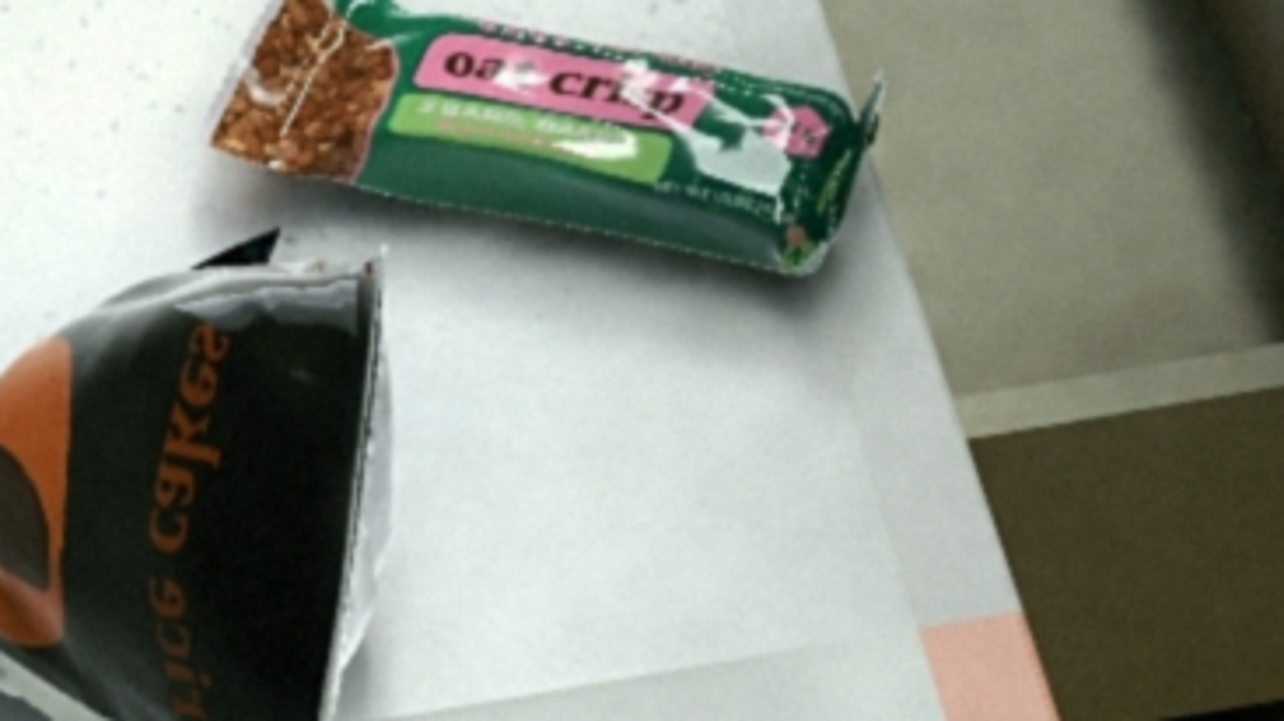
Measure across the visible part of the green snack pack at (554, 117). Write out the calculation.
Actual size ≈ 12.7 cm
Edge pixels: (245, 46), (853, 186)
Apparent size = sqrt((853 - 245)^2 + (186 - 46)^2) = 624 px
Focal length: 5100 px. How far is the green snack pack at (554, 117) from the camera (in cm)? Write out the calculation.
Distance from the camera = focal length * actual size / apparent size = 5100 * 12.7 / 624 = 103.8 cm
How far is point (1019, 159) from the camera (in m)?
1.252
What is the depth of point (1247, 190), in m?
1.237
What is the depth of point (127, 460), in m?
0.901
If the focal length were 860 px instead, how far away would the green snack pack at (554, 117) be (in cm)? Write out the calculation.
Distance from the camera = focal length * actual size / apparent size = 860 * 12.7 / 624 = 17.5 cm
